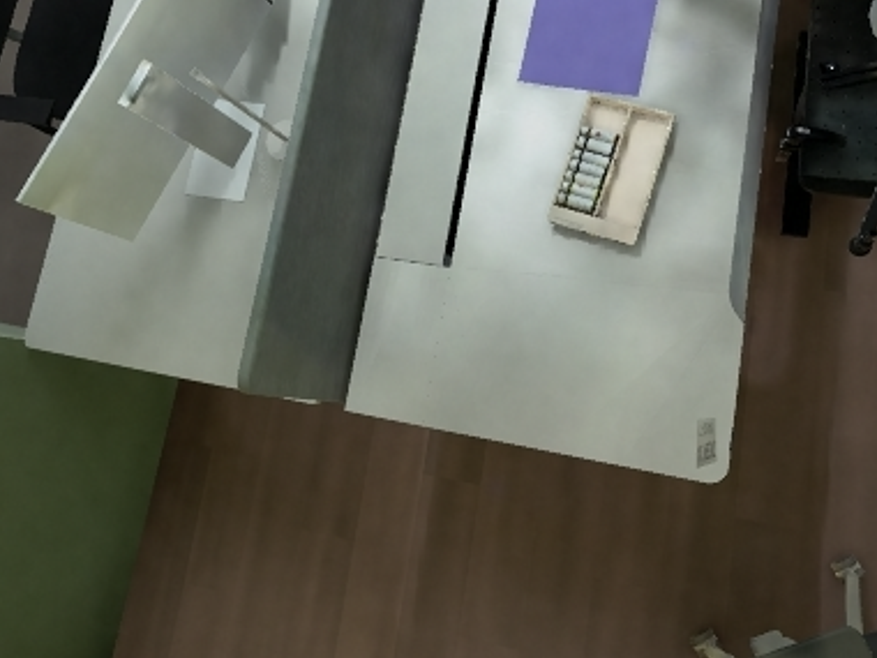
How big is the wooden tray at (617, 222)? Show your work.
Real size ≈ 28.3 cm
Edges: (590, 232), (633, 104)
Size in the image = sqrt((633 - 590)^2 + (232 - 104)^2) = 135 px
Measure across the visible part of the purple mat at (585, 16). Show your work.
Real size ≈ 25.5 cm
Edges: (535, 6), (650, 29)
Size in the image = sqrt((650 - 535)^2 + (29 - 6)^2) = 117 px
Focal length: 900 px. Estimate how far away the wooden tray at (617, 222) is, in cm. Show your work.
Depth = focal length * real size / size in the image = 900 * 28.3 / 135 = 188.7 cm
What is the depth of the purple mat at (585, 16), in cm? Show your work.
Depth = focal length * real size / size in the image = 900 * 25.5 / 117 = 196.2 cm
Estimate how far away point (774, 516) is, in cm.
226.0
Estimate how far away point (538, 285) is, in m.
1.834
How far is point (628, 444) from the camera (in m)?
1.714
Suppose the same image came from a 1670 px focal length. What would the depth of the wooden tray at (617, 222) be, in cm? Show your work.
Depth = focal length * real size / size in the image = 1670 * 28.3 / 135 = 350.1 cm
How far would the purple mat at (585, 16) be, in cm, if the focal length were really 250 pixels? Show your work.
Depth = focal length * real size / size in the image = 250 * 25.5 / 117 = 54.5 cm
